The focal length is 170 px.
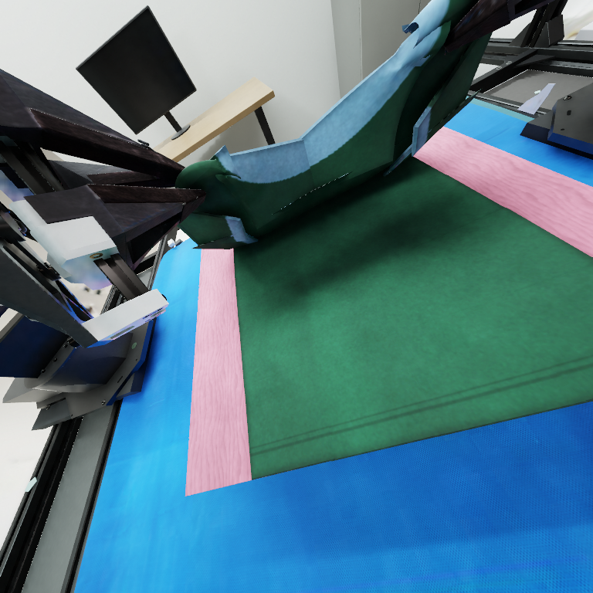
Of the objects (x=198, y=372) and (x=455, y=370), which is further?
(x=198, y=372)

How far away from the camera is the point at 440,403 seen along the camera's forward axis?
11.5cm

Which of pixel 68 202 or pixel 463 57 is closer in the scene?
pixel 68 202

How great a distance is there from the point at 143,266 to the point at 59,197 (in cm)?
63.5

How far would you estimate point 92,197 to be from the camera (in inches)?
3.10

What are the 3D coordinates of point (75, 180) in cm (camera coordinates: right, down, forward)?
(-13.6, -7.2, 10.7)

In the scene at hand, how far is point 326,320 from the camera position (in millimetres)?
169

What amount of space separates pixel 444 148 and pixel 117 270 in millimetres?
352

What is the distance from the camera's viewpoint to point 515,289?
5.05 inches

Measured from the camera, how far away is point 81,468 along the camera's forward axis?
320 mm

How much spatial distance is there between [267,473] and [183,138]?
1.987m

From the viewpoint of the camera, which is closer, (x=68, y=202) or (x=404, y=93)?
(x=68, y=202)

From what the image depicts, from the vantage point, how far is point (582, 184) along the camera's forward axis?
0.482ft

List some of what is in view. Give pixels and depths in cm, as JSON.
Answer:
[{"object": "board", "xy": [215, 363], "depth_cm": 19.8}]

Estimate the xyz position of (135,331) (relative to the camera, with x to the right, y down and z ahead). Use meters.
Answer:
(-0.339, 0.074, 0.366)

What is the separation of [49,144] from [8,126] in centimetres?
1.1

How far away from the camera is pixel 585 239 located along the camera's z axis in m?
0.130

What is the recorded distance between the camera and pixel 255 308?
207 millimetres
